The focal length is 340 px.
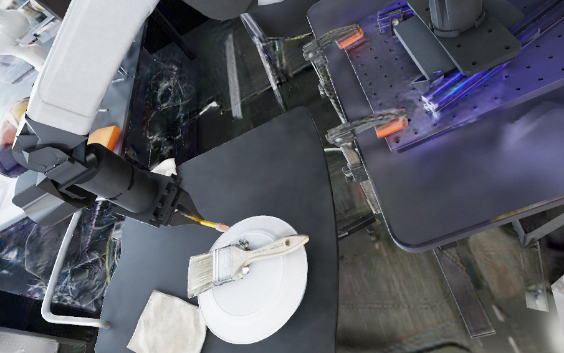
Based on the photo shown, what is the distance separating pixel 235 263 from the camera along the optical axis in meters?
0.52

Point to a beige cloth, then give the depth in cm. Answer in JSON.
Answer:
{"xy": [165, 342], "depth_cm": 61.2}

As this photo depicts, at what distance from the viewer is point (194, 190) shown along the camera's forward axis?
0.79m

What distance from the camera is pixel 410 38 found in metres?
0.51

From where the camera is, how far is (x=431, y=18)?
0.47m

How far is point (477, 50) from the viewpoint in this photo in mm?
431

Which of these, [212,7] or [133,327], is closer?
[212,7]

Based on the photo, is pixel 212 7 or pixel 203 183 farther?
pixel 203 183

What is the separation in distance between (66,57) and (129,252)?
56.1cm

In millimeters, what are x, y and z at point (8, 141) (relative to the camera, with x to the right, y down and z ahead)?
(-1175, -149, 1501)

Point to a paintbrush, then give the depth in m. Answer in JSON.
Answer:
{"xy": [210, 275], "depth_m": 0.529}

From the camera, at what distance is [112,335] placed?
2.243 ft

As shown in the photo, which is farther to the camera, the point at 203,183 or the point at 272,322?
the point at 203,183

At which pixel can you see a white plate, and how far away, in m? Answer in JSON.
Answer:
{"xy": [256, 302], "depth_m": 0.486}

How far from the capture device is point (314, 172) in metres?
0.65

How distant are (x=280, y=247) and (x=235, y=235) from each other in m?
0.10

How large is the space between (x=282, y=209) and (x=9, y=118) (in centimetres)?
150.0

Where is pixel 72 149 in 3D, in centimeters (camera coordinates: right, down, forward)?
(-24.4, -3.1, 40.6)

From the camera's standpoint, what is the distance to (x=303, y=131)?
0.72 m

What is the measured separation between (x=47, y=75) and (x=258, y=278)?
354mm
